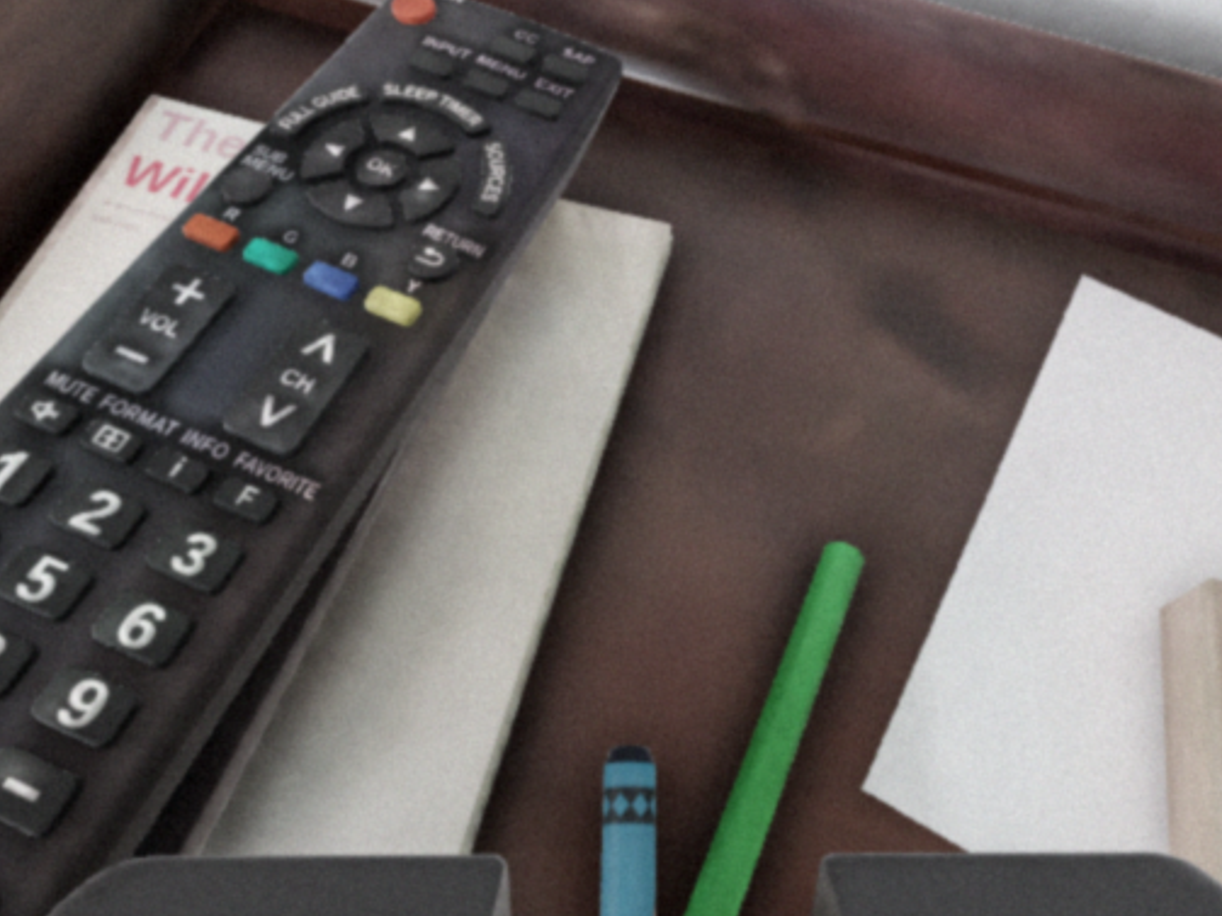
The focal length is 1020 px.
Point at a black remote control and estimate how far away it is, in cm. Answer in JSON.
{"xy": [59, 569], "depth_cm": 13.0}
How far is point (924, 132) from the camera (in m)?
0.232
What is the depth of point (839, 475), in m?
0.206
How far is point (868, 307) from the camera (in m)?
0.227
